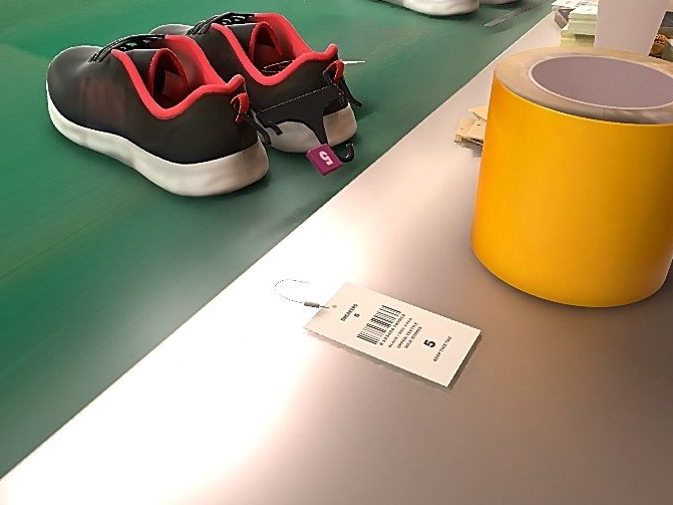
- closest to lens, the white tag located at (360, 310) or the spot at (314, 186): The white tag located at (360, 310).
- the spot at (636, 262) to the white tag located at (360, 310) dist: 147mm.
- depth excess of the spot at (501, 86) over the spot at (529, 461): 60mm.
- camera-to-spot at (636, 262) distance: 361mm.
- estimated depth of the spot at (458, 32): 857mm.
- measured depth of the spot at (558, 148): 333mm.
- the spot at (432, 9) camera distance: 903mm.
